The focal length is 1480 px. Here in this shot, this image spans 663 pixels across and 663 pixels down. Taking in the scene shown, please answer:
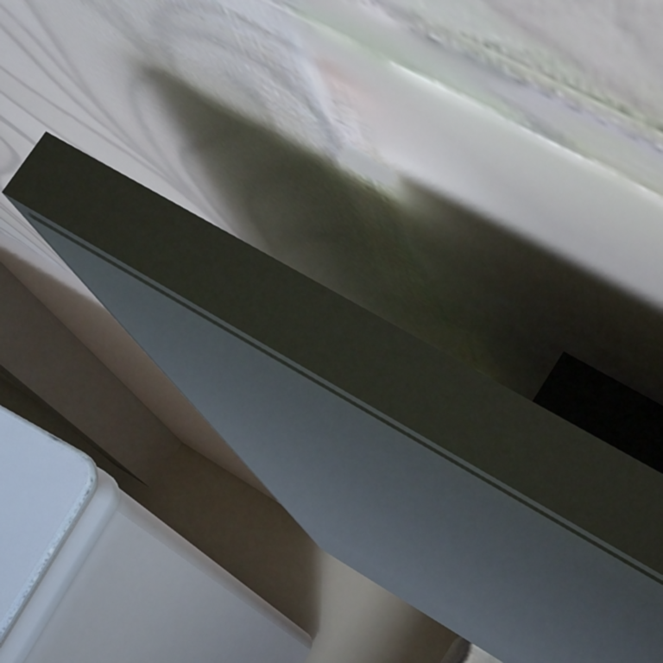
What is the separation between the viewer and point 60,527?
37.14 inches

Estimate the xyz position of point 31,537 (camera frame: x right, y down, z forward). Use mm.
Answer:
(-191, 131, 944)

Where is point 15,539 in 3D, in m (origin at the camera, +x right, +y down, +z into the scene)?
(-0.202, 0.133, 0.945)

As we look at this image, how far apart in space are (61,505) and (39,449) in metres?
0.042

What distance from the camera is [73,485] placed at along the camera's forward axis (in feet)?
3.120

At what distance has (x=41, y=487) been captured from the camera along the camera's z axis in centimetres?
95.4

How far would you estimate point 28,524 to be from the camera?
3.109 feet

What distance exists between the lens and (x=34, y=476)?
0.958 meters

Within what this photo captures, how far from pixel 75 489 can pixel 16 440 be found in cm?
5.4

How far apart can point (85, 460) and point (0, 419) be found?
0.067m

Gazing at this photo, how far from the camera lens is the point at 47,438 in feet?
3.165

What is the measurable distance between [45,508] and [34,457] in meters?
0.035

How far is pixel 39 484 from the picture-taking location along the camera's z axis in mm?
955

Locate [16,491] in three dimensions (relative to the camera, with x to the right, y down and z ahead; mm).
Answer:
(-203, 103, 956)

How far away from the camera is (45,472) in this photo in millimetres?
957

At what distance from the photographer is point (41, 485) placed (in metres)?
0.955

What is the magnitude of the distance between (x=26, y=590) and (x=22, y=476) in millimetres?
74

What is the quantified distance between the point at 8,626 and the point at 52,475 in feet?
0.324
